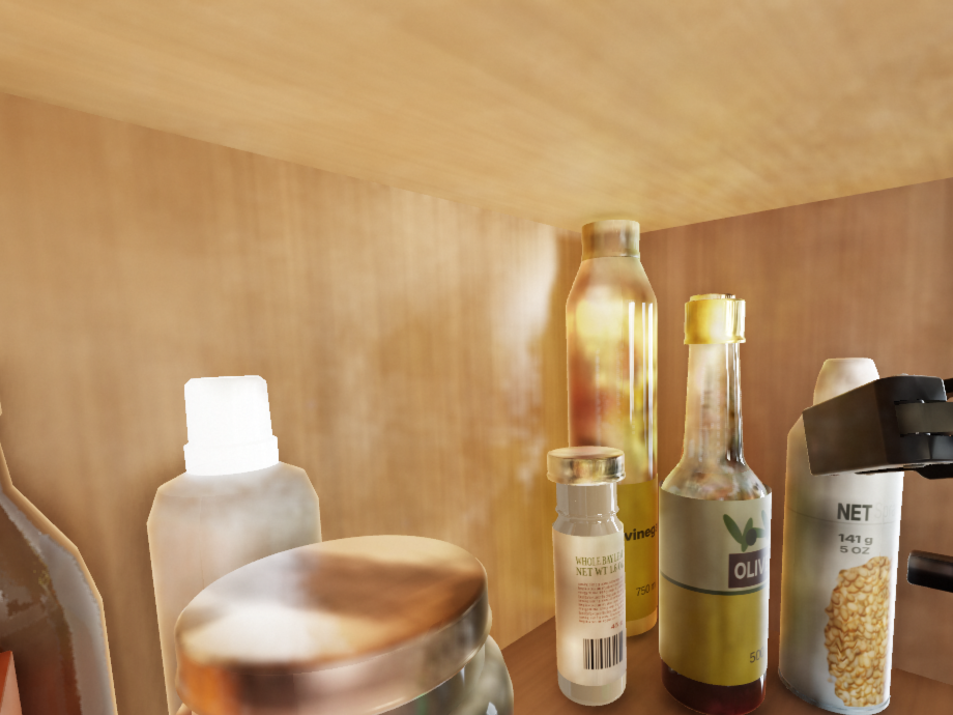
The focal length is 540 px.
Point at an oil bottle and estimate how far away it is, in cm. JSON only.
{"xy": [727, 646], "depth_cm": 27.9}
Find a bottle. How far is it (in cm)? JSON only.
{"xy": [844, 528], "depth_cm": 27.8}
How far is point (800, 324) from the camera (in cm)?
34.3
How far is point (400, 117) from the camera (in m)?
0.194
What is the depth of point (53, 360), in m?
0.180
